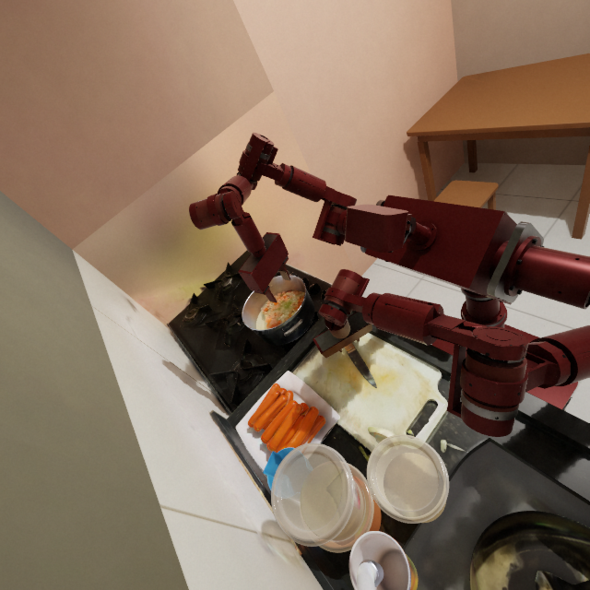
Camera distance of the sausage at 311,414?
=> 756 mm.
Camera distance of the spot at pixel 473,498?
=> 671 mm.
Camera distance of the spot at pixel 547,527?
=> 588 mm.
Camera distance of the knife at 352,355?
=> 863 mm.
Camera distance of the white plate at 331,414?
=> 768 mm.
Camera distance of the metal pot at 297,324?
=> 973 mm.
